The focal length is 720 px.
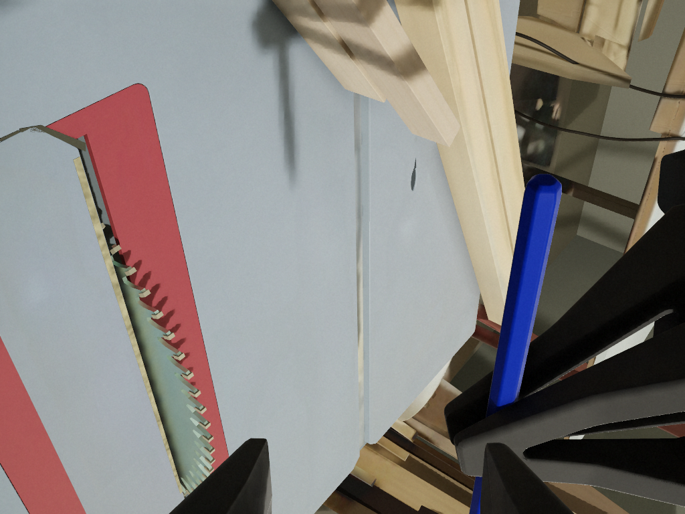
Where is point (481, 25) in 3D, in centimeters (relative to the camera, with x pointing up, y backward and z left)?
(12.7, -39.3, -7.6)

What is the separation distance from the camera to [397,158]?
0.423 m

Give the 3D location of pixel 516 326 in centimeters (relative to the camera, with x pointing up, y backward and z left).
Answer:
(-1.4, -14.8, -3.6)

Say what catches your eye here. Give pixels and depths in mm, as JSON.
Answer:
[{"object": "thin pale wooden strip", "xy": [402, 77], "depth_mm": 300}]

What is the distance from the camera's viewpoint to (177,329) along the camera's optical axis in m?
0.324

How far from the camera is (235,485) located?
91mm

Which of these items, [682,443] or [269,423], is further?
[269,423]

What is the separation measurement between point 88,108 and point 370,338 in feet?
0.962

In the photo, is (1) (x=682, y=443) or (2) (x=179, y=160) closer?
(1) (x=682, y=443)

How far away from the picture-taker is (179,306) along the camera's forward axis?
318mm

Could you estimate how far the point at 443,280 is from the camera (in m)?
0.557

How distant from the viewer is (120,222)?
0.890ft

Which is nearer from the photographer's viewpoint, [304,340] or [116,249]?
[116,249]

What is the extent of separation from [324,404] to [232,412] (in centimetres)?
10.0

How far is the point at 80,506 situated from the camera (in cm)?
31.9

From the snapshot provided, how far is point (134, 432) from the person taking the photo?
1.074ft

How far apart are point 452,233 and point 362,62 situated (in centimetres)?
24.8

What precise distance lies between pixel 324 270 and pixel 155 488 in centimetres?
14.5
